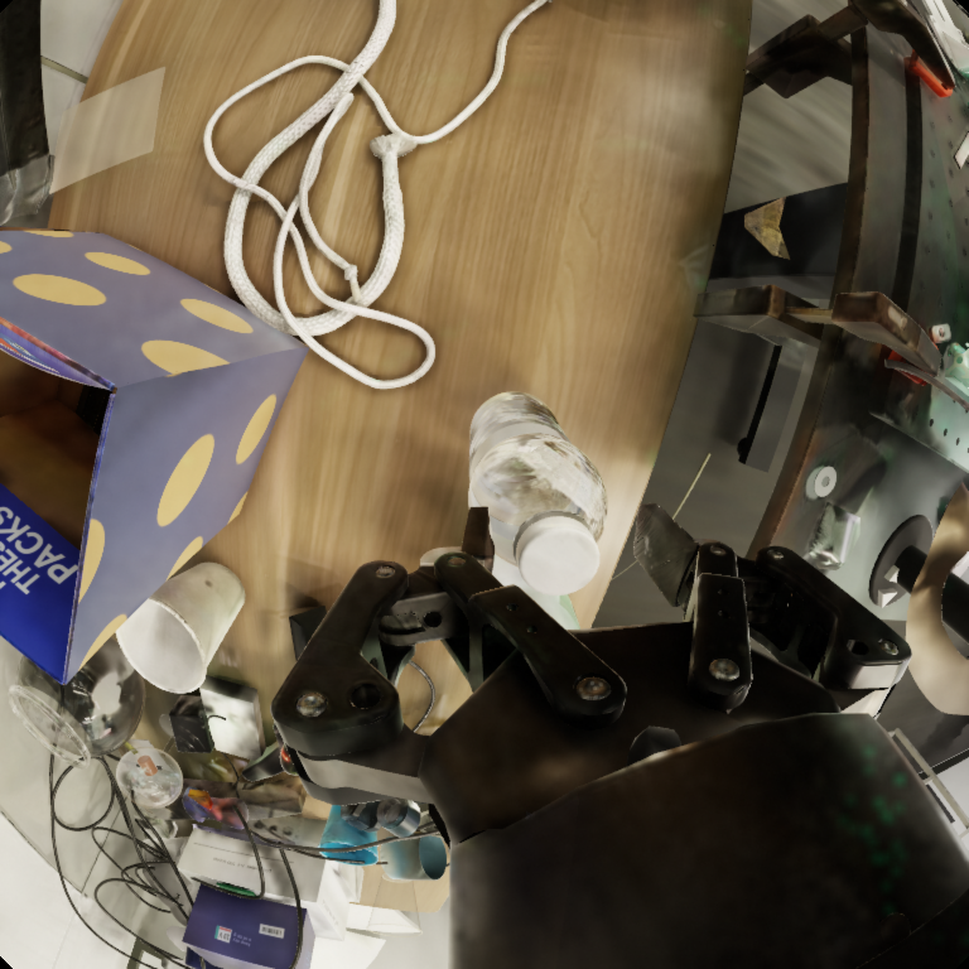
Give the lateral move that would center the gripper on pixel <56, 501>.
Measured sideways from the fingers, the position of pixel <56, 501> is 33.0 centimetres to the left.

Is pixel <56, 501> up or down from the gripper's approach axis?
In the gripper's frame, the vertical direction toward pixel <56, 501> is down.

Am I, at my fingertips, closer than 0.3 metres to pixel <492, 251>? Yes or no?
Yes.

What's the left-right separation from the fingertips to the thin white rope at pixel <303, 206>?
For the fingers to line up with the thin white rope at pixel <303, 206>, the hand should shift 15.4 centimetres to the left.

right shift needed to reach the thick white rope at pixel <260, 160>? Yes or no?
No.

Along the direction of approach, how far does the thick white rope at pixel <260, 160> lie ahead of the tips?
Ignoring sideways offset, the thick white rope at pixel <260, 160> is ahead of the fingertips along the gripper's pointing direction by 17.0 centimetres.

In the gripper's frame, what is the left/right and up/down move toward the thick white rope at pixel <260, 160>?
The in-plane displacement from the gripper axis to the thick white rope at pixel <260, 160> amounts to 19.0 centimetres to the left and 20.5 centimetres up.

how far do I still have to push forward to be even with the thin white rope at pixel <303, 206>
Looking down the gripper's axis, the fingertips are behind the thin white rope at pixel <303, 206> by 17.1 centimetres.

